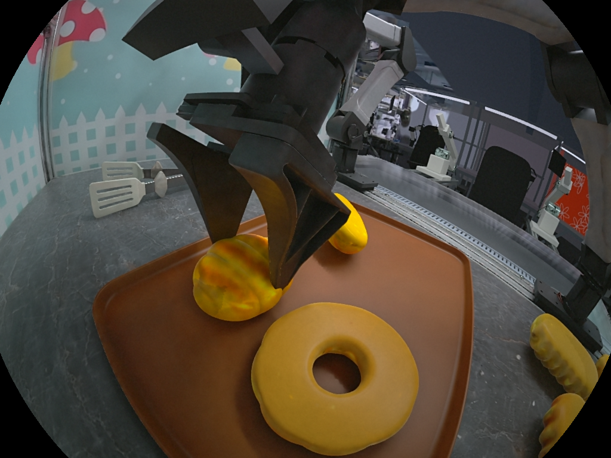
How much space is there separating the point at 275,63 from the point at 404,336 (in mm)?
210

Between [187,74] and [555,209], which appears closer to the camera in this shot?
[187,74]

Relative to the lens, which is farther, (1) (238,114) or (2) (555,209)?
(2) (555,209)

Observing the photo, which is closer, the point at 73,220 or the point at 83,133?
the point at 73,220

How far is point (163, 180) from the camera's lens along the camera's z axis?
11.81 inches

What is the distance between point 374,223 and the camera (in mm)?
341

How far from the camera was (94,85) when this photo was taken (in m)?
0.31

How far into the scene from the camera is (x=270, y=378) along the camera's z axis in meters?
0.10

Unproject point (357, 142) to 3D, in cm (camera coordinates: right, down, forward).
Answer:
(12.1, -20.0, 49.3)

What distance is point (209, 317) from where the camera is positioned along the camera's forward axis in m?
0.15

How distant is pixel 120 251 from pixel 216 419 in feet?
0.65

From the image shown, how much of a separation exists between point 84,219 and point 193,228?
0.612 feet

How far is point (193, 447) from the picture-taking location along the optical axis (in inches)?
2.69

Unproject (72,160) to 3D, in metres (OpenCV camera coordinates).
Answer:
(-0.637, -0.187, 0.364)

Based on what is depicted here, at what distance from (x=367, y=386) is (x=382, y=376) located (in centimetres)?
1.2

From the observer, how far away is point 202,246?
214 millimetres

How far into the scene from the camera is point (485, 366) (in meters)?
0.13
